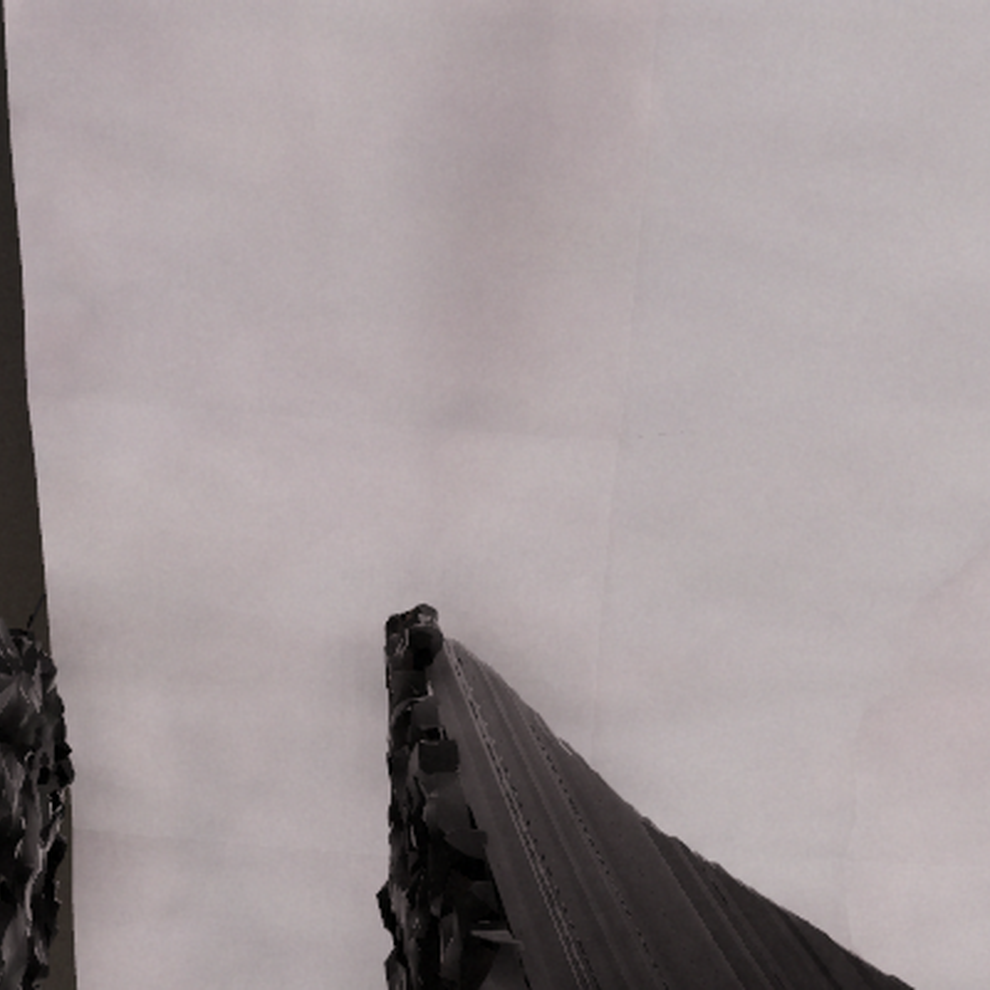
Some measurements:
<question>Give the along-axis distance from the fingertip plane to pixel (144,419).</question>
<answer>1.2 centimeters</answer>
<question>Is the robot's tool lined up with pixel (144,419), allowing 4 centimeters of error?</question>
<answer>yes</answer>
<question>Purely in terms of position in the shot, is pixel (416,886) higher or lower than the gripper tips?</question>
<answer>lower</answer>
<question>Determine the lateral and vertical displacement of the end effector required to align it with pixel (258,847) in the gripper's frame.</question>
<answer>right 0.1 centimeters; down 2.0 centimeters</answer>
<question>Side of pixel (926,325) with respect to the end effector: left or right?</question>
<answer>right</answer>
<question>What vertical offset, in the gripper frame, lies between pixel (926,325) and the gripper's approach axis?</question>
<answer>up 2.2 centimeters</answer>
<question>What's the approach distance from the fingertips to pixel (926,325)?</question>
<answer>1.1 centimeters</answer>
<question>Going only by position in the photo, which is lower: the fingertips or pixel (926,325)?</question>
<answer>the fingertips</answer>
